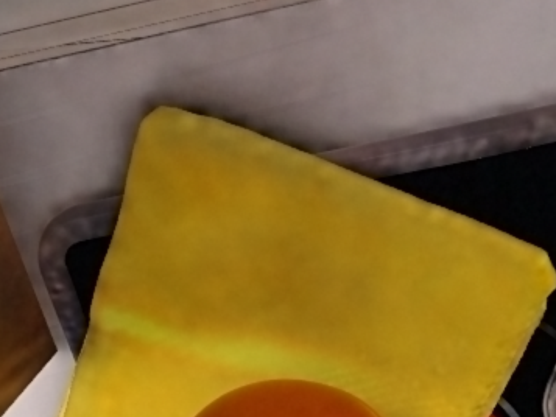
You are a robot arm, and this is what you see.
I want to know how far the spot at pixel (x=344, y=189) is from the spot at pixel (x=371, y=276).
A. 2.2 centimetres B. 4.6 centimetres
A
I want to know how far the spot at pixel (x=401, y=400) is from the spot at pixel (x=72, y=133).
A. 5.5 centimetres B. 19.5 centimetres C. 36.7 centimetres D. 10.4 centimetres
D
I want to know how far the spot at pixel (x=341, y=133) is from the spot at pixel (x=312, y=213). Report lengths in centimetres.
2.1 centimetres
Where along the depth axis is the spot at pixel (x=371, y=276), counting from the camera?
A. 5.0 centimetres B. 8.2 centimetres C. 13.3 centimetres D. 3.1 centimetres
C
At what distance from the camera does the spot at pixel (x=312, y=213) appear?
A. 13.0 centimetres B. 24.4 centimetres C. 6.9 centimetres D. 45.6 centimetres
A
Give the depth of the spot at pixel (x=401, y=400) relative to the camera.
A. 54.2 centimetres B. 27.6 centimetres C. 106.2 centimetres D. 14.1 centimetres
D
